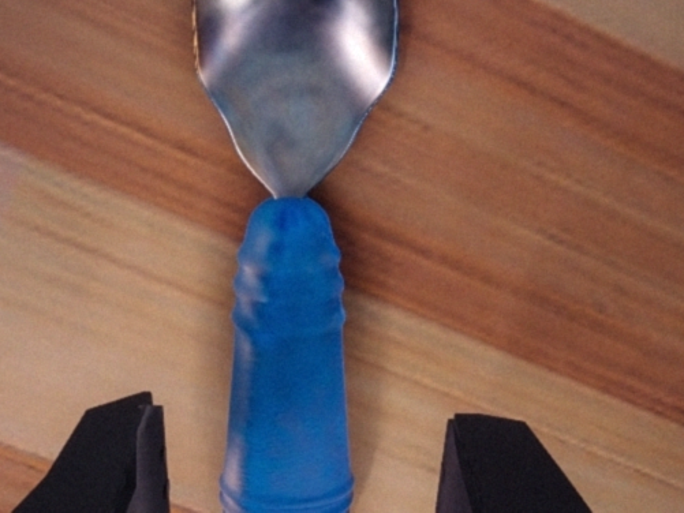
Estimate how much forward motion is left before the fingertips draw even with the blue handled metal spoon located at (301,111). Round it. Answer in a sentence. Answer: The remaining forward travel before the fingers are even with the blue handled metal spoon located at (301,111) is 3 cm.
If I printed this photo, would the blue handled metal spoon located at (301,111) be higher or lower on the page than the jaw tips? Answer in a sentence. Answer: In the photo, the blue handled metal spoon located at (301,111) appears higher than the jaw tips.
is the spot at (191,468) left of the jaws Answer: yes
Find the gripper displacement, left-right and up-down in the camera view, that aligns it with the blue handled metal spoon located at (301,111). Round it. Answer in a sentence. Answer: The end effector points straight at the blue handled metal spoon located at (301,111) after shifting 0 cm to the left and 5 cm up.
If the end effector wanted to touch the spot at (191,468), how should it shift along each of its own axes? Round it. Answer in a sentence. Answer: Using the gripper's own axes, the move from the fingertips to the spot at (191,468) is 2 cm to the left, 2 cm down and 3 cm forward.
